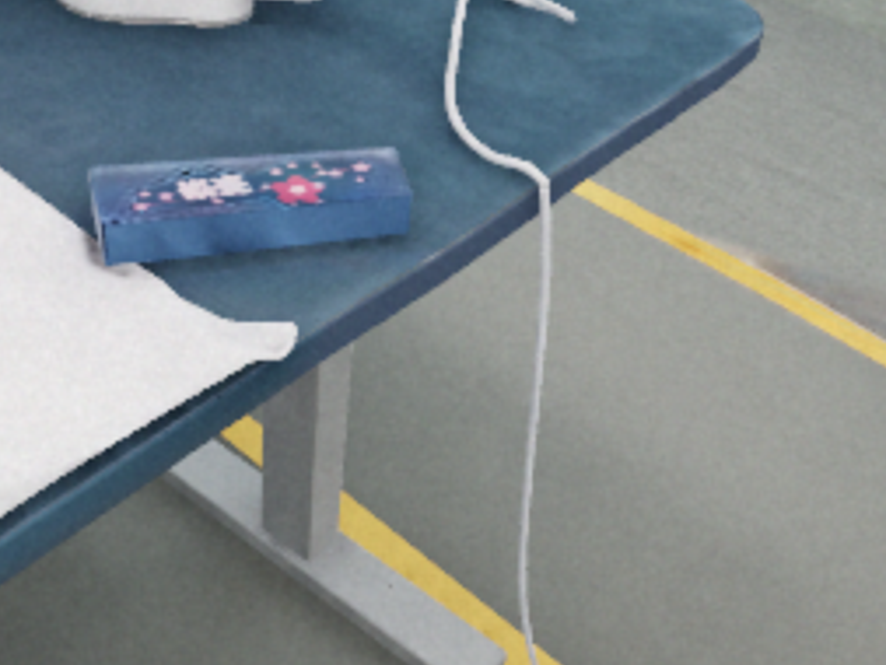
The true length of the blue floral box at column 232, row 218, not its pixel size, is 15.6 centimetres.
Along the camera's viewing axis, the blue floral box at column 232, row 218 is 58.0 centimetres out.
